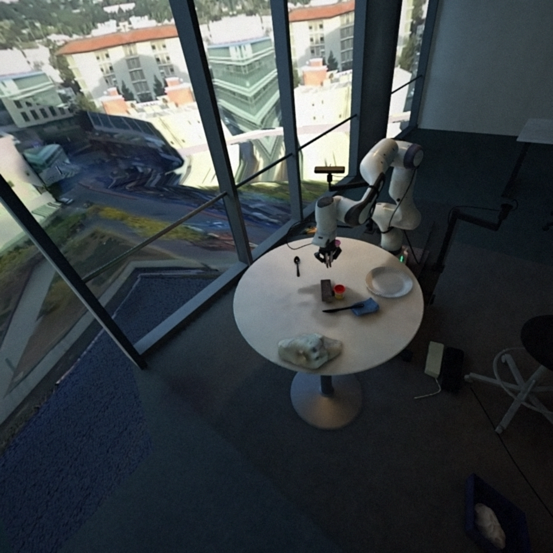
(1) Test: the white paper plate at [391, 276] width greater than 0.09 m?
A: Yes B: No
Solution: A
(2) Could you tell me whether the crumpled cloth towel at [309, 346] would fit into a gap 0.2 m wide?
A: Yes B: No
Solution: A
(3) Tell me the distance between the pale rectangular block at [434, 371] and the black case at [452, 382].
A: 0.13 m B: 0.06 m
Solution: A
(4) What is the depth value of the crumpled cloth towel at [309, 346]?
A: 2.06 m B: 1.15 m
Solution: B
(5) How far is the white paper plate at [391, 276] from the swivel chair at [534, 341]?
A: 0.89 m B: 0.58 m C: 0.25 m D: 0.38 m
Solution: A
